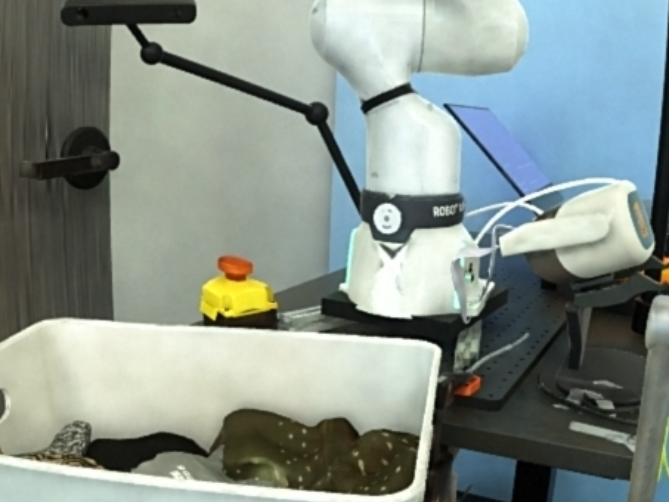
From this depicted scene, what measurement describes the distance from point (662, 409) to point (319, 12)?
655mm

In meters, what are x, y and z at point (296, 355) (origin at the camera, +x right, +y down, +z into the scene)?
(-0.035, 0.093, 0.698)

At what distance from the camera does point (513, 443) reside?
702mm

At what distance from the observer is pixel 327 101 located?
1.953m

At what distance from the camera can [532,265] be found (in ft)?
2.582

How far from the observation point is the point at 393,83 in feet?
2.804

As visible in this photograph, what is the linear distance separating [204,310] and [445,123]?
0.361 m

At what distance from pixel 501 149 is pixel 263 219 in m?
0.666

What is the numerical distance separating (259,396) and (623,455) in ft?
1.113

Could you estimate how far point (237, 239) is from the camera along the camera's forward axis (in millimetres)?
1716

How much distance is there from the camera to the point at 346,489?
61.2cm

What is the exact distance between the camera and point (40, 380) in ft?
2.331

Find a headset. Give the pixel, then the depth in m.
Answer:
(595, 238), 0.741 m

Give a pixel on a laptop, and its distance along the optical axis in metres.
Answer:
(519, 176), 1.263 metres

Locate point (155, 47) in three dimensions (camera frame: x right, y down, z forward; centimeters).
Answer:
(-23.7, -27.1, 99.9)

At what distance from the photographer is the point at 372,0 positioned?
33.13 inches
